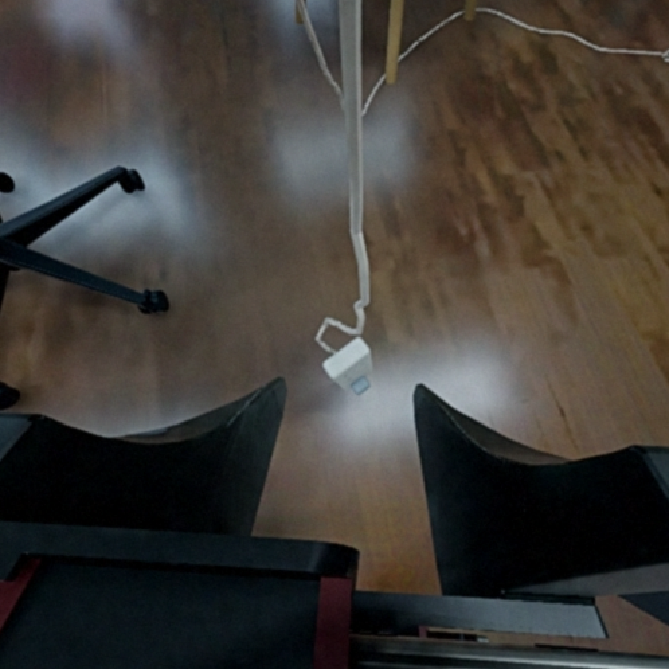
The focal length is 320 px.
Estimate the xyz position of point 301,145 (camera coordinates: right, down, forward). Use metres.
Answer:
(-0.093, -0.572, 0.993)

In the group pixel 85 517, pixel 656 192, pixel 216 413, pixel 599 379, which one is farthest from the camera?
pixel 656 192

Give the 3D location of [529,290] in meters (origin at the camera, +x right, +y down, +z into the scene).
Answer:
(0.516, -0.112, 0.800)

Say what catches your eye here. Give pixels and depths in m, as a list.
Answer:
- white power strip (339,368): 0.459 m

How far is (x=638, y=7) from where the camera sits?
112.1 cm

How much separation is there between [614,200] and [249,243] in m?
1.046

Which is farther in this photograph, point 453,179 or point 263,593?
point 453,179

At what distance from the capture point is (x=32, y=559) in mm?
29

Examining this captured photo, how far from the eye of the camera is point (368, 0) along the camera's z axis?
47.03 inches

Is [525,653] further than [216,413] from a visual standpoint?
No

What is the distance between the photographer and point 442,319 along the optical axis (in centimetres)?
78.9

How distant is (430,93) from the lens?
103.6cm

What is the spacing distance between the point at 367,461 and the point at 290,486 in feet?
0.579

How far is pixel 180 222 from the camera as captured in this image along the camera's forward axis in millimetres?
925

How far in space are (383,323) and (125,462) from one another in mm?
760

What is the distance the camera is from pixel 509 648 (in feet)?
0.089

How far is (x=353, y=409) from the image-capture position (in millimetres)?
731

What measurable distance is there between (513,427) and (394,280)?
460 millimetres
